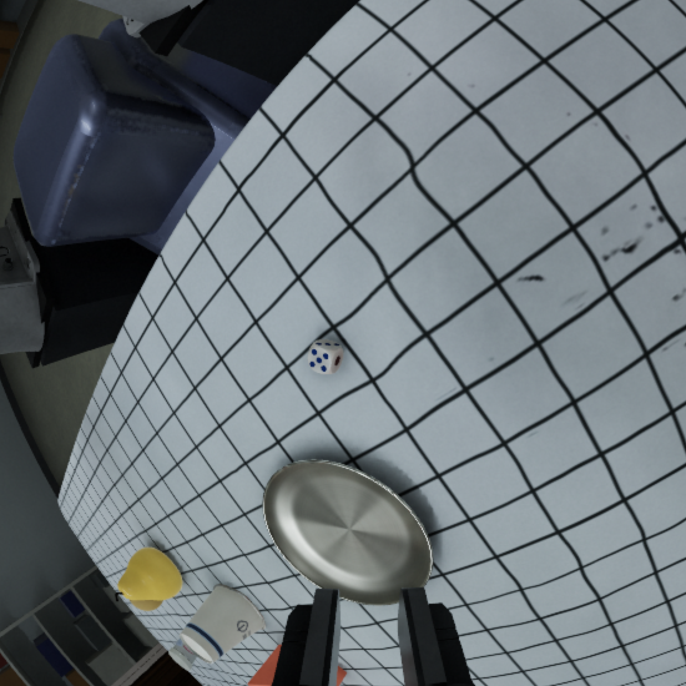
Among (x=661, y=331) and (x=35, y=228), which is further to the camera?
(x=35, y=228)

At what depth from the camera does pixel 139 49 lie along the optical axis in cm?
33.3

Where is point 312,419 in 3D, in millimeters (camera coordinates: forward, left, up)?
(259, 20, -51)

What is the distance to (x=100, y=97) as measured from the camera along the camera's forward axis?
0.272 m

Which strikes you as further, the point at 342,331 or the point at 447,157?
the point at 342,331

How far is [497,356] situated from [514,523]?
10.8 centimetres

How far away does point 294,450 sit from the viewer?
0.273 m

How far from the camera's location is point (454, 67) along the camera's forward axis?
16.4 centimetres

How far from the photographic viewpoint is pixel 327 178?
21.2 centimetres

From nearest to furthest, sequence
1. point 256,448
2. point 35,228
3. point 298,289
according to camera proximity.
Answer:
point 298,289 < point 256,448 < point 35,228

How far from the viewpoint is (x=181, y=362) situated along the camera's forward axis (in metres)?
0.308

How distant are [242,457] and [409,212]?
0.224 m

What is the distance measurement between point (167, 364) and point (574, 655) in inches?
16.62

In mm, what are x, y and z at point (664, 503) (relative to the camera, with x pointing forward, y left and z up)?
(161, -185, -91)

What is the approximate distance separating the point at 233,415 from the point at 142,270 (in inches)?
15.94

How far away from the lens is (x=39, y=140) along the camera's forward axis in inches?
12.52

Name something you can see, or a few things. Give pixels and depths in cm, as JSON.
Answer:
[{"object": "yellow pear", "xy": [152, 584], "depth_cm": 38.8}, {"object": "white die", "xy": [328, 356], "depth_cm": 22.2}, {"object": "white cup", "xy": [226, 618], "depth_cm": 34.3}, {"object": "silver metal plate", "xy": [356, 558], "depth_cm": 27.3}]

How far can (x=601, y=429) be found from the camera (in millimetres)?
174
